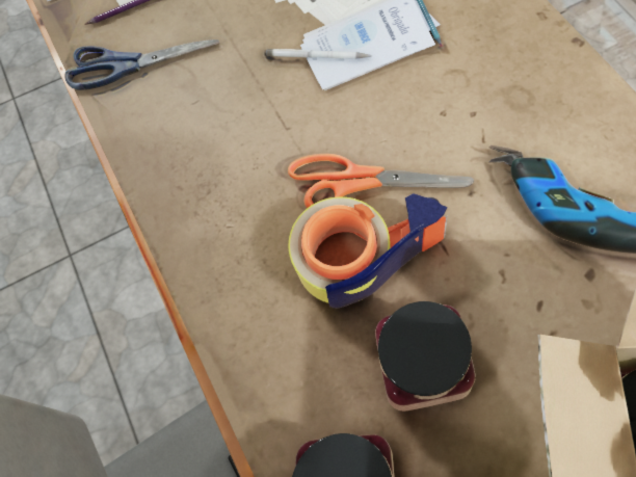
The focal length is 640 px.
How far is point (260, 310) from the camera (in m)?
0.669
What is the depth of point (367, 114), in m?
0.778
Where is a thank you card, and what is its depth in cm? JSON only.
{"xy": [387, 23], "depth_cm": 83.3}
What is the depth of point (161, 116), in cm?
78.4
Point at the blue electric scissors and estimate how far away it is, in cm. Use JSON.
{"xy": [567, 215], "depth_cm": 66.9}
